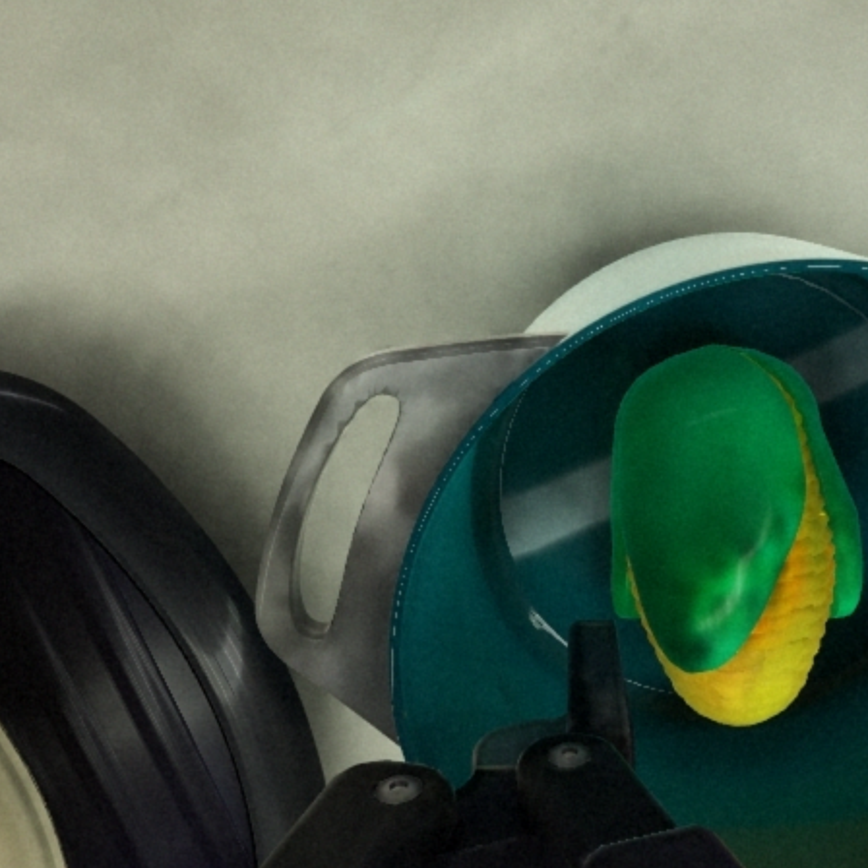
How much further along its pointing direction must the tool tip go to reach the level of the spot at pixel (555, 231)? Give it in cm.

6.4

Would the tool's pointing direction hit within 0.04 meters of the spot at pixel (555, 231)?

No.

